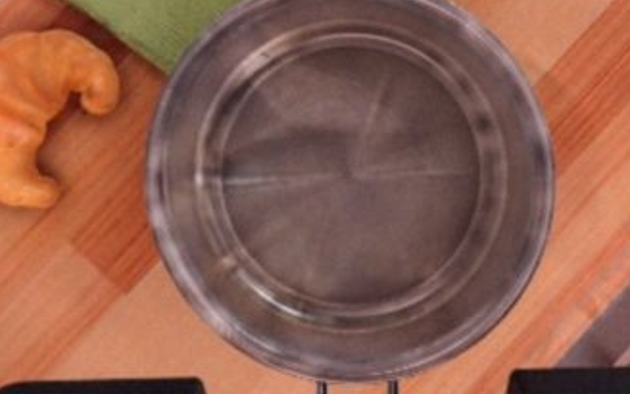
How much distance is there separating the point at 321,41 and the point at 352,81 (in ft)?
0.05

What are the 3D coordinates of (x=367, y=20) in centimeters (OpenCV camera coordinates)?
(1.5, -4.9, 14.8)

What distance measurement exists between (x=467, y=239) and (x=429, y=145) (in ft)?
0.10

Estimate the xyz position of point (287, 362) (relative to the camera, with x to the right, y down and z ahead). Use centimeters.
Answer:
(-0.6, 3.9, 13.3)

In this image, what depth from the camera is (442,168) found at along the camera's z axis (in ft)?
0.51

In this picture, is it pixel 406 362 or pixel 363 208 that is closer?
pixel 406 362

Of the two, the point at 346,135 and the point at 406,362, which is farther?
the point at 346,135

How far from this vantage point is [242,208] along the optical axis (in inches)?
6.29

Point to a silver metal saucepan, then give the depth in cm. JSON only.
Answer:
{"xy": [390, 137], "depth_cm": 15.7}

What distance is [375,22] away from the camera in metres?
0.15

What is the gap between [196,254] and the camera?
14.1 centimetres

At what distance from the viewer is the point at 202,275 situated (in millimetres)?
137

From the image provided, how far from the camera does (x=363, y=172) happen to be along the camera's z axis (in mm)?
158

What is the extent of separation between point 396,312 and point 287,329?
3.3 centimetres

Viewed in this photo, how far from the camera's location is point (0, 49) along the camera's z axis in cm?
18.5

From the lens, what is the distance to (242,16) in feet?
0.42

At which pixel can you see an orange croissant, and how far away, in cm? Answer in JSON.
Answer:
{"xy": [0, 106], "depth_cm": 18.5}

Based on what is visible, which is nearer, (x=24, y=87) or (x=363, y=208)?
(x=363, y=208)
